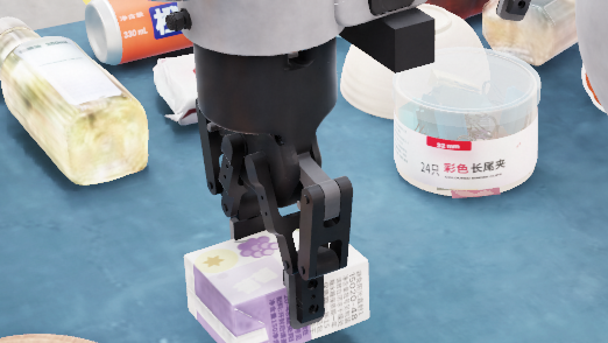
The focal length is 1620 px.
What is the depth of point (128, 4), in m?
1.260
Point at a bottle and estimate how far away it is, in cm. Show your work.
Position in the image: (108, 145)
Endpoints: (31, 136), (107, 71)
Size in pixels = sqrt((107 - 31)^2 + (136 - 71)^2) = 100 px
Real size ≈ 7.2 cm
Depth = focal length * real size / size in pixels = 1620 * 7.2 / 100 = 116.6 cm
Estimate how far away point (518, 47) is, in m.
1.277
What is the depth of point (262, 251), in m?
0.925
